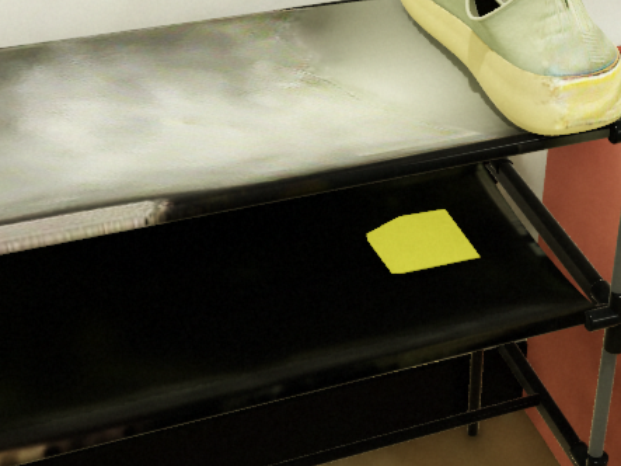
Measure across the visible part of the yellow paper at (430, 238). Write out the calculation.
Actual size ≈ 7.9 cm
Opposite edges: (376, 250), (462, 232)
Apparent size = √((462 - 376)² + (250 - 232)²) = 88 px
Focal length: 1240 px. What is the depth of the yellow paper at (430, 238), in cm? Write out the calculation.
Distance from the camera = focal length · actual size / apparent size = 1240 · 7.9 / 88 = 111.3 cm
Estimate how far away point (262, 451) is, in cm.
133.4
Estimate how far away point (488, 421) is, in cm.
143.4
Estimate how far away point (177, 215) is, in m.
0.777
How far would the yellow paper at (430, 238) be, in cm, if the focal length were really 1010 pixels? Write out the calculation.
Distance from the camera = focal length · actual size / apparent size = 1010 · 7.9 / 88 = 90.7 cm
